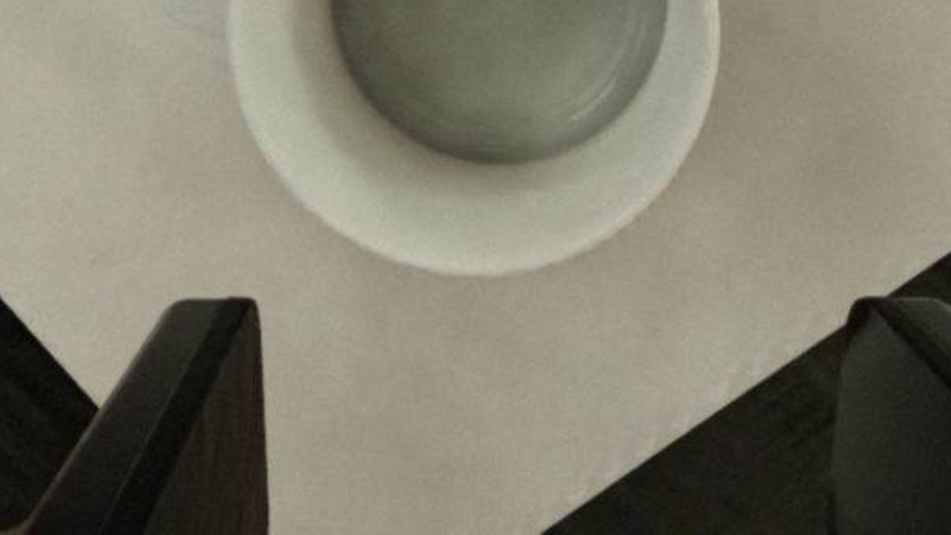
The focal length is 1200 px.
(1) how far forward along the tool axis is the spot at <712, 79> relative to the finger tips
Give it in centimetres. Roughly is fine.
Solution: 14 centimetres
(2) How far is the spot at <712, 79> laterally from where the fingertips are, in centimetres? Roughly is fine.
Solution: right: 4 centimetres
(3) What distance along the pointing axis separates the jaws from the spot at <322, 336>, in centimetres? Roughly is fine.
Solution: 23 centimetres
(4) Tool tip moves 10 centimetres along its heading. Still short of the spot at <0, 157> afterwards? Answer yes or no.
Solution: yes
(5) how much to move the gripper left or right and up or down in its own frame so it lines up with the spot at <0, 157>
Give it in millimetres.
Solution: left: 135 millimetres and down: 40 millimetres
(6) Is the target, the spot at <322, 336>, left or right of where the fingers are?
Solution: left
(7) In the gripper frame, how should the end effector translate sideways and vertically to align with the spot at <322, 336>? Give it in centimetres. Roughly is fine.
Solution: left: 5 centimetres and down: 9 centimetres
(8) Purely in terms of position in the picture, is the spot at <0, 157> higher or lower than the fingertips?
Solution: higher
